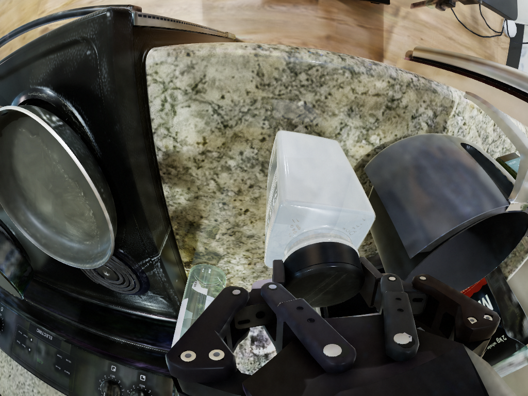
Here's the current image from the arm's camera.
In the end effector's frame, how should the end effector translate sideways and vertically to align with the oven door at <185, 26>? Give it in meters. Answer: left 0.186 m, then up 0.328 m
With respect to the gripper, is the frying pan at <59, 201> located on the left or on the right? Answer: left
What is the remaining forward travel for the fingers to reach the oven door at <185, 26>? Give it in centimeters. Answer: 19.5 cm
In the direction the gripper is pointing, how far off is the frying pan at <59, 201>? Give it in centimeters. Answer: 8.9 cm
